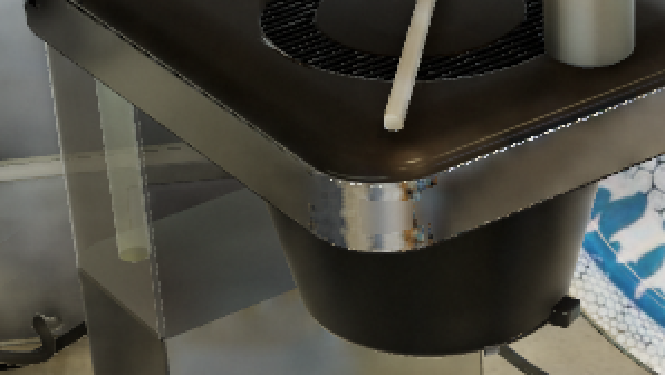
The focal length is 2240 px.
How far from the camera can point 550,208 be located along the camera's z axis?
798 millimetres

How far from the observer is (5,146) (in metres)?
1.243

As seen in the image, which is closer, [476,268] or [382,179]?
[382,179]

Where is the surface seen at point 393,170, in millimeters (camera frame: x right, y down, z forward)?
(20, -5, 726)

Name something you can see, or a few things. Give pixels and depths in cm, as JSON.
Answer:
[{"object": "chopstick", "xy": [413, 47], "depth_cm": 77.1}]

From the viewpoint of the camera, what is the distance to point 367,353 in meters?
0.984

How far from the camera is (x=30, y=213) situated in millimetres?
1239

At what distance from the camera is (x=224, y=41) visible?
2.635ft

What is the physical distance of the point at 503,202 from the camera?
753 millimetres

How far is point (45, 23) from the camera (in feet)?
2.929

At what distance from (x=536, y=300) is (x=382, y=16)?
0.392 ft

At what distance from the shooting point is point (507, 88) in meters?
0.760

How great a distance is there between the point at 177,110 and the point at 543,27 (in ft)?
0.444

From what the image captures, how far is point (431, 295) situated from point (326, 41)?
0.099 meters

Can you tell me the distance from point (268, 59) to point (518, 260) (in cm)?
11.6

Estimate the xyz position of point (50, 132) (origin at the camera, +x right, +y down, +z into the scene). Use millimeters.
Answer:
(-156, -30, 1242)
